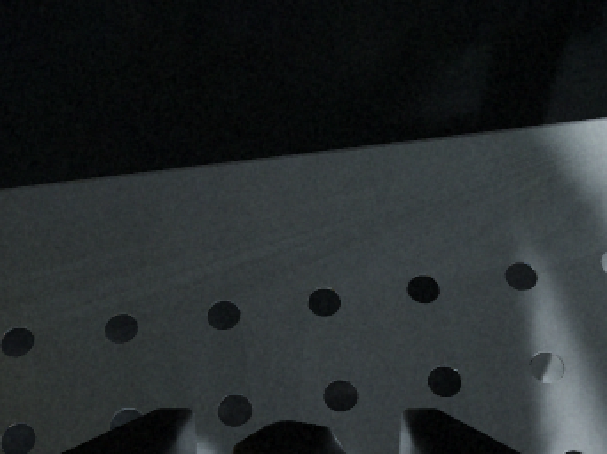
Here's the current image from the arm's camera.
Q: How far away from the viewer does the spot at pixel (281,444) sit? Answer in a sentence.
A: Seen from the camera, the spot at pixel (281,444) lies at a depth of 10.1 cm.
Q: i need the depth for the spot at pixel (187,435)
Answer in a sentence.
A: The distance between the lens and the spot at pixel (187,435) is 11.1 cm.
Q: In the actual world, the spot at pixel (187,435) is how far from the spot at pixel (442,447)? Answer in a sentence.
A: The Euclidean distance from the spot at pixel (187,435) to the spot at pixel (442,447) measures 2.8 cm.
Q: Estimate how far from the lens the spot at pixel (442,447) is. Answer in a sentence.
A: The spot at pixel (442,447) is at a depth of 9.8 cm.
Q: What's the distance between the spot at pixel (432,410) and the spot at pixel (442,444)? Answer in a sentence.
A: Measured in 3D, the distance from the spot at pixel (432,410) to the spot at pixel (442,444) is 1.5 cm.
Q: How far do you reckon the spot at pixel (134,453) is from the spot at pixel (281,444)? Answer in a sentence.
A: Measured in 3D, the distance from the spot at pixel (134,453) to the spot at pixel (281,444) is 1.4 cm.
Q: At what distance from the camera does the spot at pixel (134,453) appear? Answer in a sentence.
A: Measured from the camera, the spot at pixel (134,453) is 9.7 cm away.
